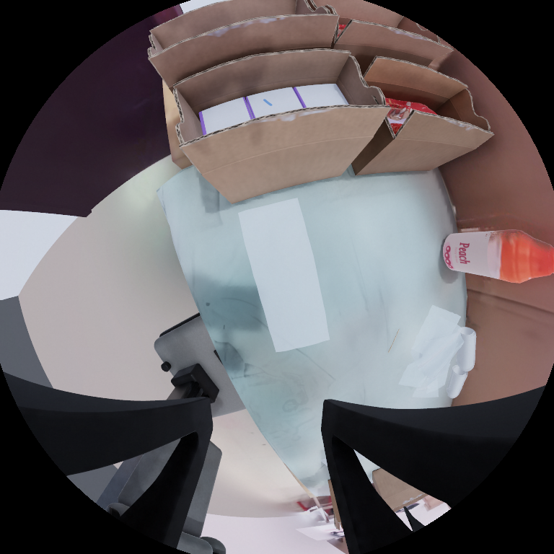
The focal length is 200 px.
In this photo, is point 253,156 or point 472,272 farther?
point 472,272

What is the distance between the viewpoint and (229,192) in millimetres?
262

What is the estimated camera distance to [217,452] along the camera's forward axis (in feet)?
1.171

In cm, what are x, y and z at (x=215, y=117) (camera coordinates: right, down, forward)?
(-7.4, -19.1, 17.8)

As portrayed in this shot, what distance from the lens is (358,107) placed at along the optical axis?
0.398 feet

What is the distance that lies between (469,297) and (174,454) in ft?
1.930

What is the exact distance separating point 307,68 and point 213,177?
7.03 inches

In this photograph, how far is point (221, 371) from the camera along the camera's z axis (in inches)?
28.16

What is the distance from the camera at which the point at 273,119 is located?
0.418 ft

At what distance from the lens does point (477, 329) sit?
0.306m

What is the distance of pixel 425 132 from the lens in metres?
0.149

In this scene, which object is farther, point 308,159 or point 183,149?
point 308,159

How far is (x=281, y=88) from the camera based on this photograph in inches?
6.84

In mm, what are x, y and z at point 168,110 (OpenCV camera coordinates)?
(-219, -336, 260)

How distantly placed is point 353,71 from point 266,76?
0.330 ft

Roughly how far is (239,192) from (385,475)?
0.962 metres

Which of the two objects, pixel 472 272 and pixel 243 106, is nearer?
pixel 243 106
